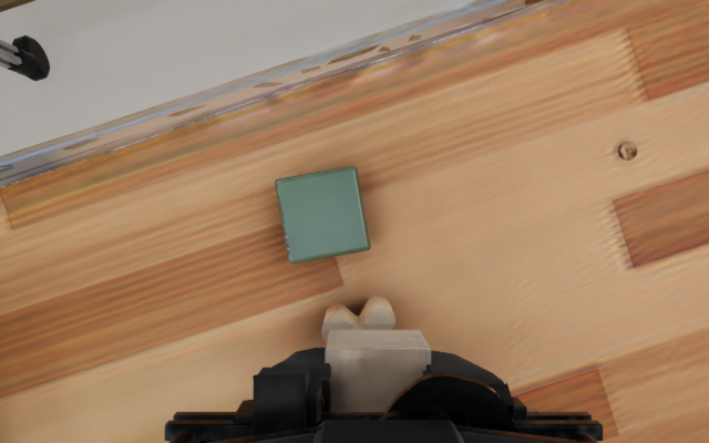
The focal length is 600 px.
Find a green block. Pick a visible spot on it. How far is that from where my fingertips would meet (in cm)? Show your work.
Where the fingertips would meet: pixel (375, 384), depth ≈ 18.4 cm
Green block: pixel (317, 219), depth ≈ 20.4 cm
Forward = object depth − fingertip depth = 20.4 − 18.4 = 2.0 cm
Right of the fingertips ≈ -1.9 cm
Down from the fingertips ≈ -5.1 cm
Straight-line distance = √(forward² + right² + down²) = √(2.0² + (-1.9)² + (-5.1)²) = 5.8 cm
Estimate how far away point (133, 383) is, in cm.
23.5
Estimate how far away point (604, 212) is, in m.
0.233
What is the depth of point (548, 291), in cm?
23.4
